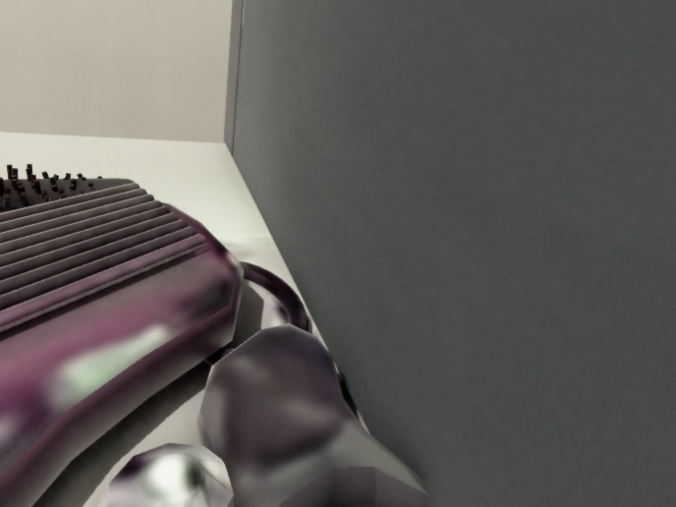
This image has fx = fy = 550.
Is point (173,215) further back in the scene than point (335,275)?
(A) No
(B) Yes
-> B
From point (666,171), how far is point (191,337)?
(A) 41 cm
(B) 11 cm
(C) 21 cm
-> B
Check whether point (191,337) lies at a greater depth than point (666,171).
(A) Yes
(B) No
-> A
Give the range difference of point (305,285) relative to point (527,269).
(A) 15 cm
(B) 10 cm
-> B
